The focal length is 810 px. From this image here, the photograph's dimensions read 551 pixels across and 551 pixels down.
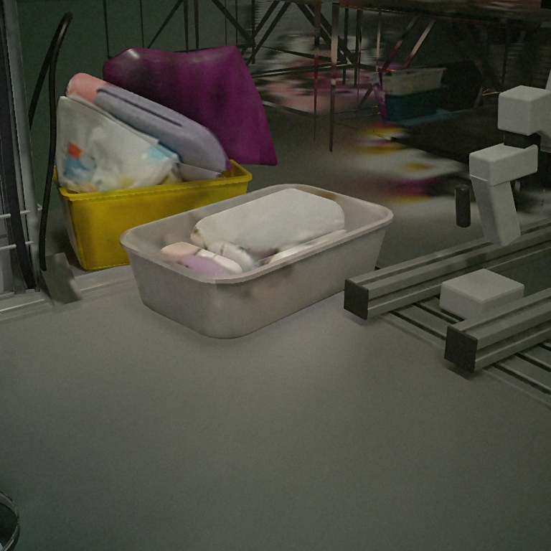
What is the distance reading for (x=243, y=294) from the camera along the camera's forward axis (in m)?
0.667

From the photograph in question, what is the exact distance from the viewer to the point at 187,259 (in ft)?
2.340

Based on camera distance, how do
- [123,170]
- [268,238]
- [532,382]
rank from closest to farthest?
[532,382] < [268,238] < [123,170]

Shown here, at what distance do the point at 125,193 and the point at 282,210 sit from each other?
15.6 centimetres

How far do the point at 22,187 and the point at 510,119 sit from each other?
443 millimetres

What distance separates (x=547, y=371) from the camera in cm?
65.5

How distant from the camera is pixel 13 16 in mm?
682

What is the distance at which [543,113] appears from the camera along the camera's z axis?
688mm

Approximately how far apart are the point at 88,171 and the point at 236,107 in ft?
0.602

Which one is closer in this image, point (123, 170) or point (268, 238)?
point (268, 238)

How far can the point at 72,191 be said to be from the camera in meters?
0.885

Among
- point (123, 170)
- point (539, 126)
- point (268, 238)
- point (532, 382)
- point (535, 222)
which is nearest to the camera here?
point (532, 382)

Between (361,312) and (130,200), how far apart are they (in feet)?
0.850

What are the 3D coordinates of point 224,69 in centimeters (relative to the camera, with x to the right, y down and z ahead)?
(-5.5, -22.0, 85.9)

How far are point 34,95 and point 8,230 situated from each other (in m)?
0.149

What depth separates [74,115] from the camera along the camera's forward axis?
0.771m

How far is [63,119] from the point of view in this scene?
2.531ft

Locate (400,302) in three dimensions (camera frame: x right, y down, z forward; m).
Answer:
(0.116, 0.025, 0.749)

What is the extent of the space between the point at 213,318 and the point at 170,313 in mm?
57

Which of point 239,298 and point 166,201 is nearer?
point 239,298

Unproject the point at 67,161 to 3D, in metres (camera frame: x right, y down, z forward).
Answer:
(-0.203, -0.111, 0.786)

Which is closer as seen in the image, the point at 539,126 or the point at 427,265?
the point at 539,126

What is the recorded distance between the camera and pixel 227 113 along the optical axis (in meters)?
0.877
